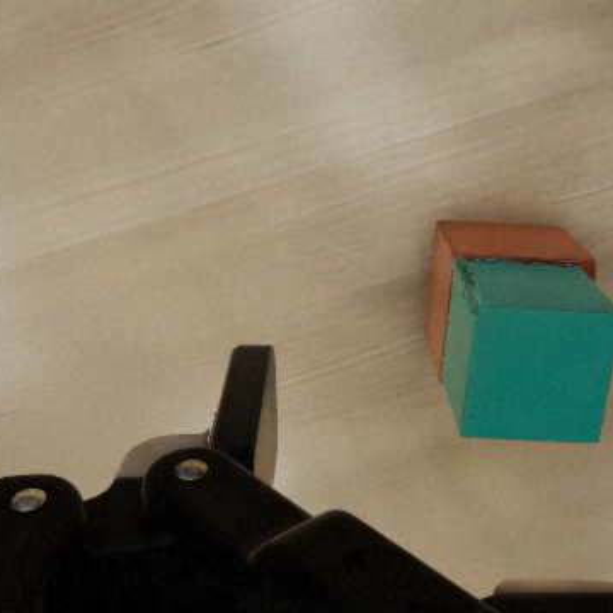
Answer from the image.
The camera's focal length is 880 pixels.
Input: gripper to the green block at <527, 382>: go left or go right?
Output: right
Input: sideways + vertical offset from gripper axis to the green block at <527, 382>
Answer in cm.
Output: right: 2.8; down: 5.3
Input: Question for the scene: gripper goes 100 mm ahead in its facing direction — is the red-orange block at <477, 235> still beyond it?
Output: Yes.
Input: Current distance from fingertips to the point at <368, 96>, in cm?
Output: 19.2
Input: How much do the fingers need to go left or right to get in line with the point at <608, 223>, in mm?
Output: right: 78
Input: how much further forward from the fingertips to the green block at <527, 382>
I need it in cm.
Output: 9.2
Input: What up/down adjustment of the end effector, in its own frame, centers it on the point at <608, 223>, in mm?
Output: down: 32
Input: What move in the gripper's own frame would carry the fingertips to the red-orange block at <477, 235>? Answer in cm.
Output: right: 2.2; down: 2.9; forward: 16.4
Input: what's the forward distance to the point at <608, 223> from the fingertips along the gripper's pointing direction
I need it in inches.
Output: 7.5
